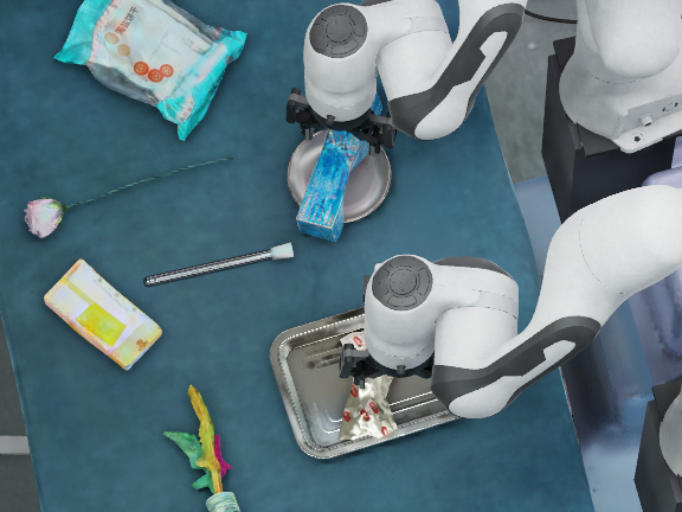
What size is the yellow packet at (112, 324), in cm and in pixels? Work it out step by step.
Real span ≈ 14.9 cm
Endpoints: (60, 278), (144, 352)
Span in pixels = √((144 − 60)² + (352 − 278)²) = 112 px
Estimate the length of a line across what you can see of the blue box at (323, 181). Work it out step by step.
Real span ≈ 5.0 cm
Endpoints: (310, 177), (345, 189)
Span in pixels = √((345 − 310)² + (189 − 177)²) = 37 px
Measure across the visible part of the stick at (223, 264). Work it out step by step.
Real span ≈ 16.9 cm
Endpoints: (143, 282), (271, 254)
Span in pixels = √((271 − 143)² + (282 − 254)²) = 131 px
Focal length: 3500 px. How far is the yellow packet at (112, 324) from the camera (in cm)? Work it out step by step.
Distance from the camera = focal length × real span ÷ span in pixels = 3500 × 14.9 ÷ 112 = 465.6 cm
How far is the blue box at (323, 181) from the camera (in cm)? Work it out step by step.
Distance from the camera = focal length × real span ÷ span in pixels = 3500 × 5.0 ÷ 37 = 473.0 cm
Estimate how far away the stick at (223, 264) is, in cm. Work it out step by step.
Distance from the camera = focal length × real span ÷ span in pixels = 3500 × 16.9 ÷ 131 = 451.5 cm
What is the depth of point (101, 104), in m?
4.621
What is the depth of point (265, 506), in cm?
442.2
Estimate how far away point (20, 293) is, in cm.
452.4
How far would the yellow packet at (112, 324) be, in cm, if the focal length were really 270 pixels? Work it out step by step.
Distance from the camera = focal length × real span ÷ span in pixels = 270 × 14.9 ÷ 112 = 35.9 cm
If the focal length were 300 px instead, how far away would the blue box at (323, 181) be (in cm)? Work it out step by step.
Distance from the camera = focal length × real span ÷ span in pixels = 300 × 5.0 ÷ 37 = 40.5 cm
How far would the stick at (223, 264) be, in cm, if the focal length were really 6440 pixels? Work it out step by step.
Distance from the camera = focal length × real span ÷ span in pixels = 6440 × 16.9 ÷ 131 = 830.8 cm
